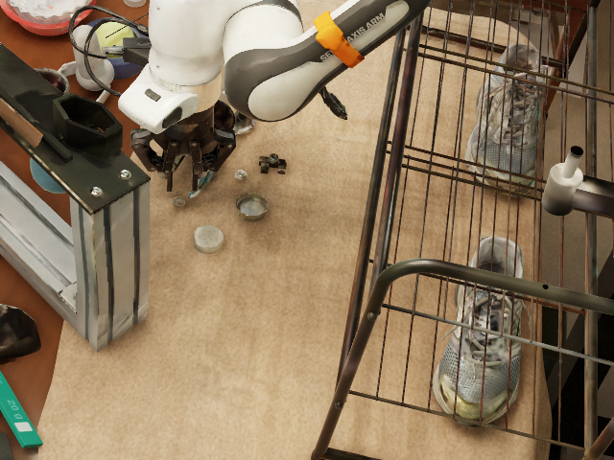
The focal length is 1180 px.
The actual distance between the black shoe rack at 379,282 and the green packet at 9,399 is close to 0.52 m.
The actual distance between pixel 420,202 and pixel 366,409 is close to 0.36 m.
The actual distance between pixel 236,196 and pixel 306,383 is close to 0.32 m.
The actual distance between pixel 56,276 and pixel 393,193 is close to 0.48 m.
